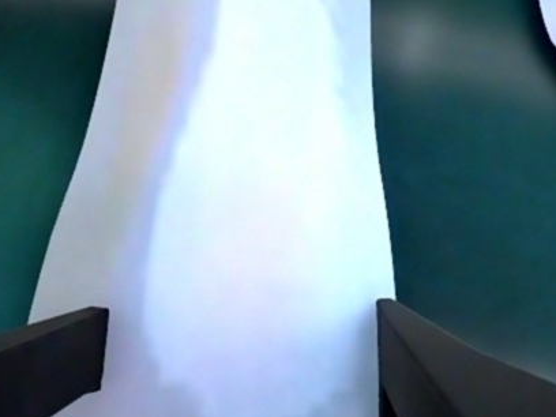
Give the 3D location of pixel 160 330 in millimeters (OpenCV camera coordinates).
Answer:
(-15, 16, 79)

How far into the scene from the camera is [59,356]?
0.230 feet

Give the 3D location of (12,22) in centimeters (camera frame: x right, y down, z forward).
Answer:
(-6.7, -4.8, 14.7)

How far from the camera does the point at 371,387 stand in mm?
84

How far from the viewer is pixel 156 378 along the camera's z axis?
7.8cm

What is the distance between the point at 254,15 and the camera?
0.315 ft

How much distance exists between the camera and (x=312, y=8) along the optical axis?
9.9 cm

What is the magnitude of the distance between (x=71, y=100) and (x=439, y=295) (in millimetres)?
97

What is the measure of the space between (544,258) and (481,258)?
0.014 meters

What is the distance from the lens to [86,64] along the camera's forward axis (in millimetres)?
141

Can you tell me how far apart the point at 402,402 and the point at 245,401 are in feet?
0.082

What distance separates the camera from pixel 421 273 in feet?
0.385

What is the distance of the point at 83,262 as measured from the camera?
0.293 ft

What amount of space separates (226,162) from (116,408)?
0.037 metres

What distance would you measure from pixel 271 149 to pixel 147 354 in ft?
0.111

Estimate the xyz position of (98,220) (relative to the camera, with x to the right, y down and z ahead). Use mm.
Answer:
(-27, 1, 90)

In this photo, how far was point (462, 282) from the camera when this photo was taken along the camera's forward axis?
0.116 metres

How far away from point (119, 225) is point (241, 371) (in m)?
0.028
